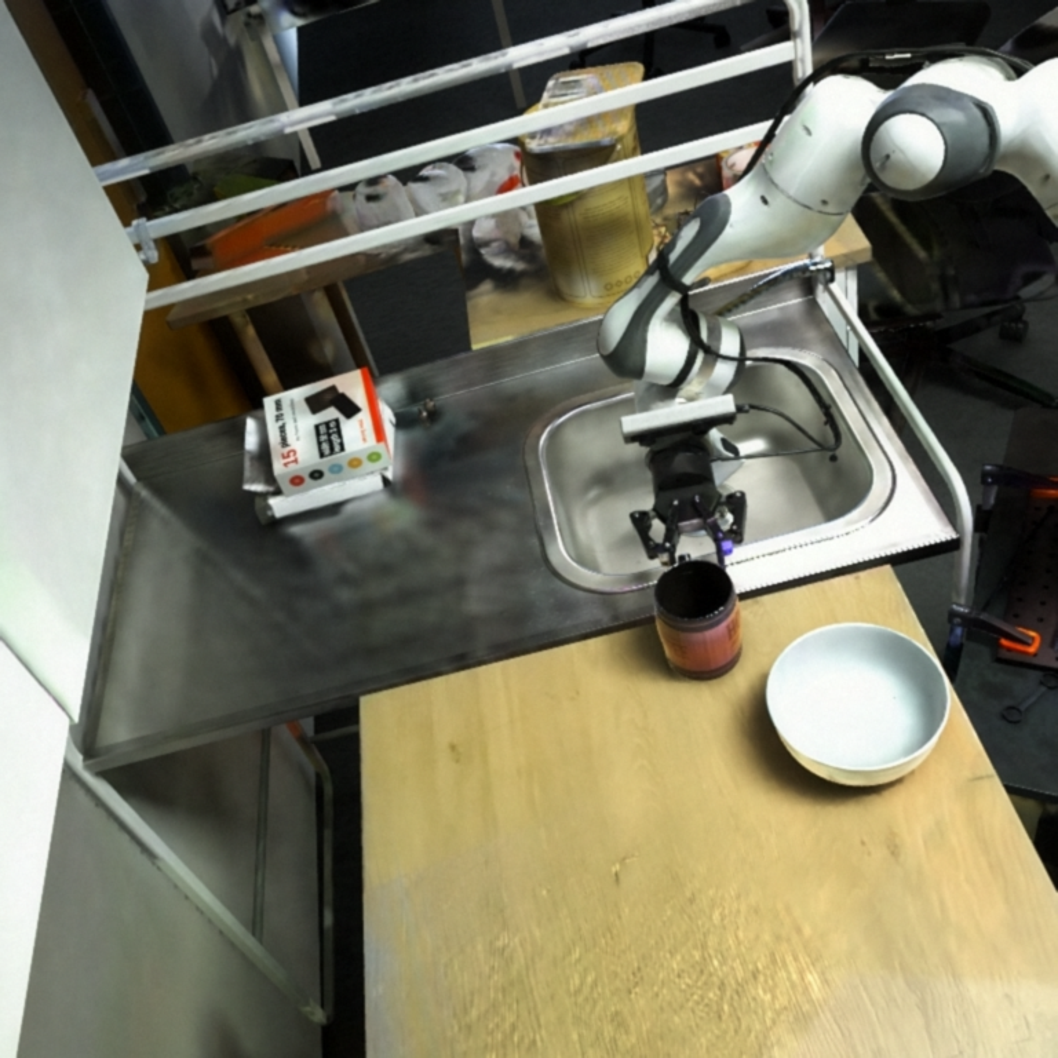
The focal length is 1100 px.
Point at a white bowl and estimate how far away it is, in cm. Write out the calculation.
Position in the image: (897, 712)
Opposite edges: (775, 662), (935, 742)
Size in pixels = √((935 − 775)² + (742 − 662)²) = 179 px
Physical size ≈ 17.8 cm
Depth = focal length × physical size ÷ size in pixels = 1100 × 17.8 ÷ 179 = 109.4 cm
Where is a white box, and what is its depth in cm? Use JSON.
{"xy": [258, 463], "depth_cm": 162.4}
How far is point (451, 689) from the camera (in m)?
1.30
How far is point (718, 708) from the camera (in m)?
1.20
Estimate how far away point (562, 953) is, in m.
1.05
